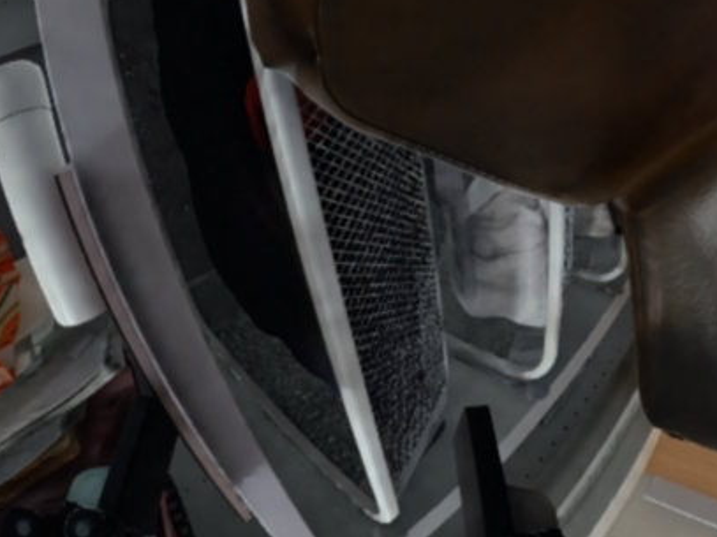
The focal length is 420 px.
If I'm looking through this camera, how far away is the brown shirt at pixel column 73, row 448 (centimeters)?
The camera is 24.2 cm from the brown shirt at pixel column 73, row 448.
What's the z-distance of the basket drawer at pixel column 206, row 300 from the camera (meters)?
Maybe 0.552 m.
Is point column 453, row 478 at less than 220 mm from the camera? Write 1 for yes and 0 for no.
0
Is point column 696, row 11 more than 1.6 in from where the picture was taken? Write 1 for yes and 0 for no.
1
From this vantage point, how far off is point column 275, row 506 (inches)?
It's 7.0 in away.
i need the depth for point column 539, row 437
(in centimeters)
Somewhere near 51.9 cm.
